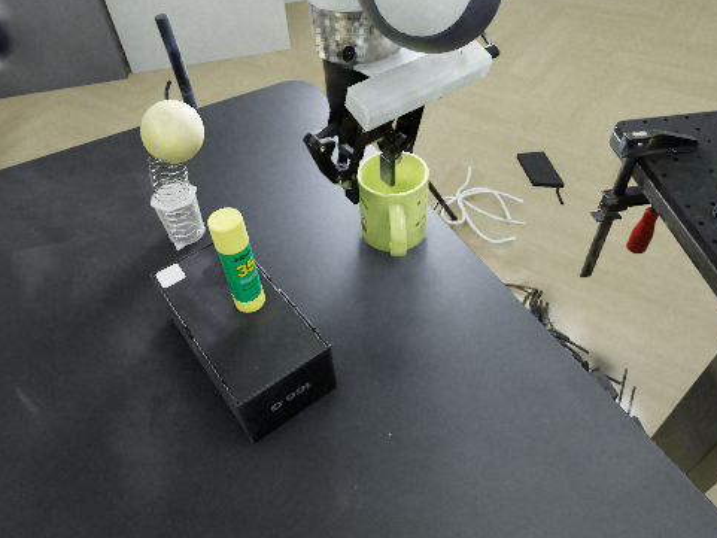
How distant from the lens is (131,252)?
0.71 meters

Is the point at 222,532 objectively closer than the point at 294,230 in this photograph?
Yes

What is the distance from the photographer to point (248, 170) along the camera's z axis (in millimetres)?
815

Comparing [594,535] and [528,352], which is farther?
[528,352]

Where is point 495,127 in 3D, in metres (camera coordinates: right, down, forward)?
(0.534, -0.555, 2.116)

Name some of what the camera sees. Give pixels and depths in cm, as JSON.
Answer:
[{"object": "glue stick", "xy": [254, 295], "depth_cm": 52.1}, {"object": "spring-mounted yellow ball", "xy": [175, 201], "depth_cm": 67.0}, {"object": "black box", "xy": [222, 333], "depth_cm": 51.9}]

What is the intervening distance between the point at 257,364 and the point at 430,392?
179 mm

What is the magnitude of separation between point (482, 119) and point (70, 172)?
1.69 meters

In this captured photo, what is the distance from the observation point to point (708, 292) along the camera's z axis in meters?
1.53

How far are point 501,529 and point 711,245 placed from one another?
40.4cm

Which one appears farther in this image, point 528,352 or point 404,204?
point 404,204

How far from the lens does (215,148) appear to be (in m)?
0.86

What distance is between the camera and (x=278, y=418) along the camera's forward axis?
520 mm

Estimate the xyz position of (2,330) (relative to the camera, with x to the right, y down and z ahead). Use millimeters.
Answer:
(-431, 74, 631)

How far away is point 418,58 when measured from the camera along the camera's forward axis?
45.7 cm

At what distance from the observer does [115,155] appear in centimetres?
86.3

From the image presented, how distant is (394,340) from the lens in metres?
0.59

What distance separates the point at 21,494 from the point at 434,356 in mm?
424
